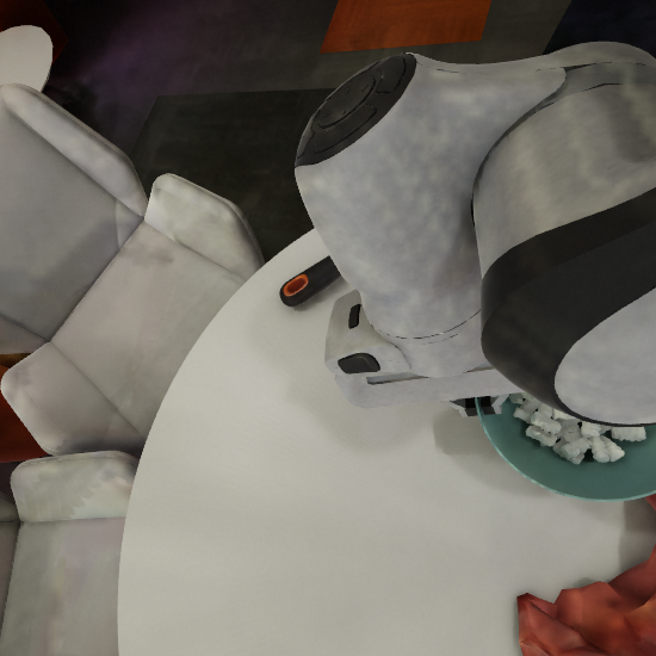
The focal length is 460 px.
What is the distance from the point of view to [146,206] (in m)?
1.184

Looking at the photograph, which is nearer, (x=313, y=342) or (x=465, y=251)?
(x=465, y=251)

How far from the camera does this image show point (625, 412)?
0.548ft

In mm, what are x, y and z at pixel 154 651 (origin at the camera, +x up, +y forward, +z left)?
(-369, 502, 199)

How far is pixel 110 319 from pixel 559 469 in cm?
101.6

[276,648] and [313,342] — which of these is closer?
[276,648]

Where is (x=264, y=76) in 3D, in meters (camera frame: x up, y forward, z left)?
(1.055, 1.964, 0.277)

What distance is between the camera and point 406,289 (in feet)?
0.826

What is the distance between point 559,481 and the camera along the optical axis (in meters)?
0.400

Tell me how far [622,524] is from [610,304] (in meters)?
0.389

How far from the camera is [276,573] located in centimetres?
49.8

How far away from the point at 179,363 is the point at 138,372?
9.9 centimetres

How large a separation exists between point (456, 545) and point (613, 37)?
0.609 metres

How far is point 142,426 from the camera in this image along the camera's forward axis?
955 millimetres

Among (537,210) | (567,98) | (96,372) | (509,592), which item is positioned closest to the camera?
(537,210)

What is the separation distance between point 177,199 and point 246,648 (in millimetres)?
844

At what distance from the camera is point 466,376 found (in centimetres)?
35.3

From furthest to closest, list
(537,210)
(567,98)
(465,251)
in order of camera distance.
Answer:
(465,251), (567,98), (537,210)

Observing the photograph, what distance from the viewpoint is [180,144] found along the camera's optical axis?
1.965 metres

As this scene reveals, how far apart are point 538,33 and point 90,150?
1493 millimetres

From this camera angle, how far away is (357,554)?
1.585ft

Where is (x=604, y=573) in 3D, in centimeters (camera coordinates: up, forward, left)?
(-22.0, 42.3, -24.5)

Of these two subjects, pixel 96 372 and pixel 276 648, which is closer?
pixel 276 648
